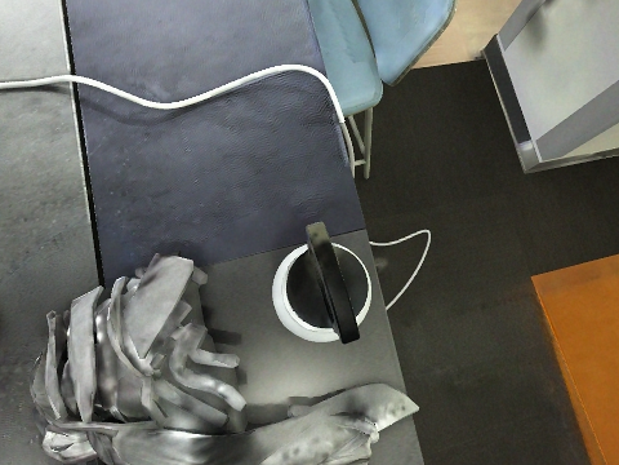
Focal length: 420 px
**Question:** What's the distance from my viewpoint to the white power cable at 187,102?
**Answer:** 60.9 cm.

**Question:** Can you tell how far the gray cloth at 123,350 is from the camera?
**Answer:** 44.7 cm.

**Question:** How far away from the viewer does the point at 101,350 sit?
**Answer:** 45.2 cm.

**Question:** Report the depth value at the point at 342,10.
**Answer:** 107.4 cm.

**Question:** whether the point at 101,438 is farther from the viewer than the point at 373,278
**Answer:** No.

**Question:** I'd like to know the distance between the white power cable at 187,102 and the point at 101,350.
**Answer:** 34.6 cm.

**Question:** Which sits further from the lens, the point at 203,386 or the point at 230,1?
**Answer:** The point at 230,1.

